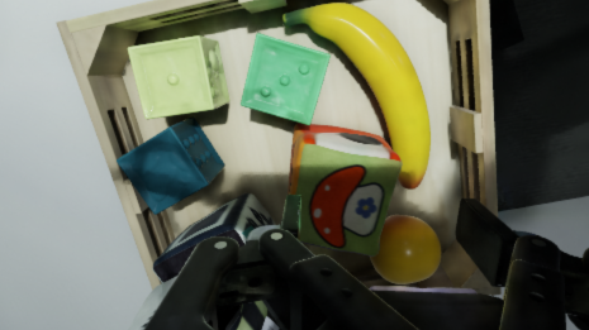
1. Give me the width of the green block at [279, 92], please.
2.1 inches
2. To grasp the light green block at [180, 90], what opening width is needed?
2.8 inches
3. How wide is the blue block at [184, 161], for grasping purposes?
2.1 inches
